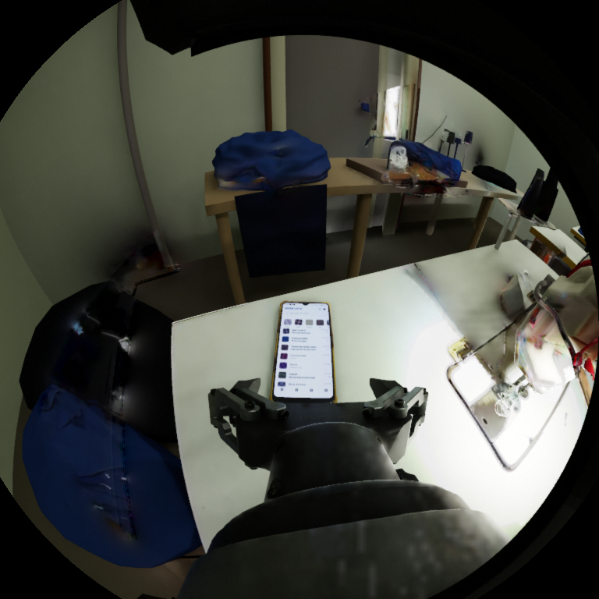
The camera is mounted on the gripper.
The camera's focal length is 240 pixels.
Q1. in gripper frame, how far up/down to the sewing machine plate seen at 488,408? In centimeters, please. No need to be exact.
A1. 7 centimeters down

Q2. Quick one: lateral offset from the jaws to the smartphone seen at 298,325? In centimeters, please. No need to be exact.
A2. 2 centimeters to the left

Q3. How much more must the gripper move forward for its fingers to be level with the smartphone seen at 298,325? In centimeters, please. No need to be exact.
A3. 11 centimeters

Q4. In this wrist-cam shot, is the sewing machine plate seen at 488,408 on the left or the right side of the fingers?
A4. right

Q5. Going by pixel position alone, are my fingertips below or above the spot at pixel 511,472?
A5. above

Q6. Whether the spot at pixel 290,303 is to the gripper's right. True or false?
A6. false

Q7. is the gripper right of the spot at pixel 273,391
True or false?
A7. true

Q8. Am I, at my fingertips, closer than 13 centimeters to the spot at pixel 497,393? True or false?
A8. false

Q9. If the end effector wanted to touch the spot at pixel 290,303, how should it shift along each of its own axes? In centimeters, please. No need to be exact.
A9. 3 centimeters to the left, then 8 centimeters up, then 14 centimeters forward

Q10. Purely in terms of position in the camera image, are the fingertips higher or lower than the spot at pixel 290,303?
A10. lower

